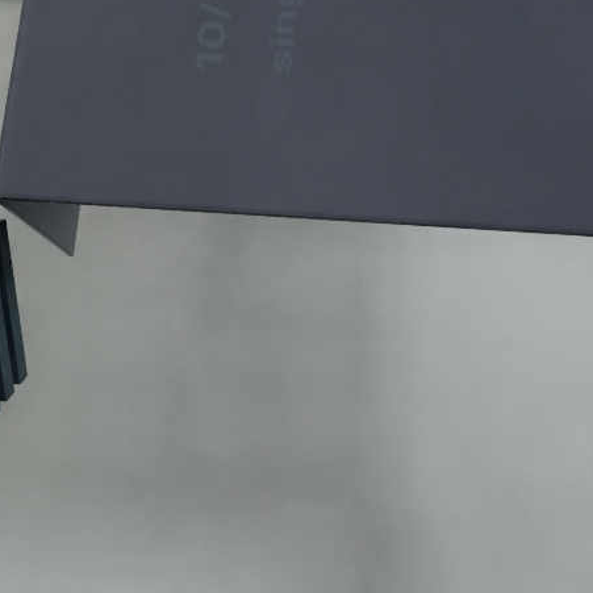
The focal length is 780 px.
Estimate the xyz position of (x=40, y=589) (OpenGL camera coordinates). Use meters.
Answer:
(-0.047, -0.053, -0.145)

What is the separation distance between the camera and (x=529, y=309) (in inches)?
6.11

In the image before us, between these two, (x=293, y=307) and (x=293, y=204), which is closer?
(x=293, y=204)

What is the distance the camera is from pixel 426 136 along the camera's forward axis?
0.077 metres

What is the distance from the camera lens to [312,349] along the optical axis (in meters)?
0.154

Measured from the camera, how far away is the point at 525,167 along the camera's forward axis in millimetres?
76

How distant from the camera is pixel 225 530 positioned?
147mm

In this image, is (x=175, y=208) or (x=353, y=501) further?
(x=353, y=501)

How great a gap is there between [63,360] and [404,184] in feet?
0.325

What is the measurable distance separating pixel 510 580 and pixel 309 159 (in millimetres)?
101

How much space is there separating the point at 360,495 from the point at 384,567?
0.013m

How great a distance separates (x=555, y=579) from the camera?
0.472 ft

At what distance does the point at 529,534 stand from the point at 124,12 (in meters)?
0.115

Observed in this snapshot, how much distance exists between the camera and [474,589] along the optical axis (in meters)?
0.144

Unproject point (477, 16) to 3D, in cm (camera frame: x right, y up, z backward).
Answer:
(1.9, 2.9, -7.9)

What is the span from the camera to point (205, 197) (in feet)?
0.250

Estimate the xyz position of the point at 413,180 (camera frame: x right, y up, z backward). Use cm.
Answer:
(1.1, 1.1, -7.6)

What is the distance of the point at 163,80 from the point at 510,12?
0.036 m

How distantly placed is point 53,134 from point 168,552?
93 mm

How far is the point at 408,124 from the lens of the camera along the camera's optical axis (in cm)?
7.7
